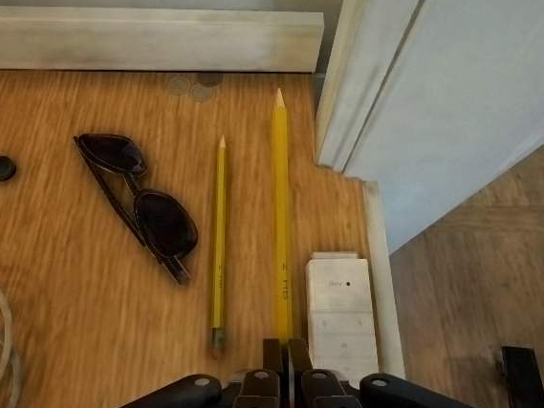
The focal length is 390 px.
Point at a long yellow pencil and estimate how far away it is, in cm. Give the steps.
Pixel: (219, 305)
Opposite edges: (215, 360), (223, 134)
Size in pixels = √((223 − 215)² + (360 − 134)²) = 226 px
Real size ≈ 17.2 cm
Depth = focal length × real size ÷ size in pixels = 390 × 17.2 ÷ 226 = 29.7 cm
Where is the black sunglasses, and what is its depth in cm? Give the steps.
Pixel: (163, 238)
Opposite edges: (119, 216), (156, 189)
Size in pixels = √((156 − 119)² + (216 − 189)²) = 46 px
Real size ≈ 3.7 cm
Depth = focal length × real size ÷ size in pixels = 390 × 3.7 ÷ 46 = 31.4 cm
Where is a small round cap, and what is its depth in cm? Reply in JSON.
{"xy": [3, 171], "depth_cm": 31.8}
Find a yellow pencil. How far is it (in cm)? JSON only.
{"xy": [282, 270], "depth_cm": 18.1}
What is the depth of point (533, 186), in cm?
115.0
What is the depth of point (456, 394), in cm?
91.6
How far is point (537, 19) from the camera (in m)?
0.177
